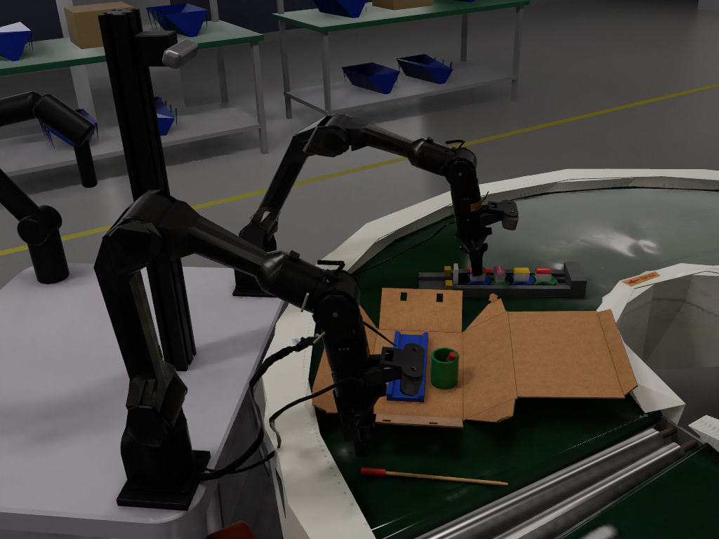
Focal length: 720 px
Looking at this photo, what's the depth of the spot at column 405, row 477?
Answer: 41 inches
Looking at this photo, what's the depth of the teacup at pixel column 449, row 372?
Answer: 47 inches
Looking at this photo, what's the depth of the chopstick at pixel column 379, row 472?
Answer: 41 inches
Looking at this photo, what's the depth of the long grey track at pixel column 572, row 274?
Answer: 58 inches
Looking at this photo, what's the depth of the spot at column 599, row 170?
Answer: 79 inches
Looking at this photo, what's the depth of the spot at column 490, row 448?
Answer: 43 inches
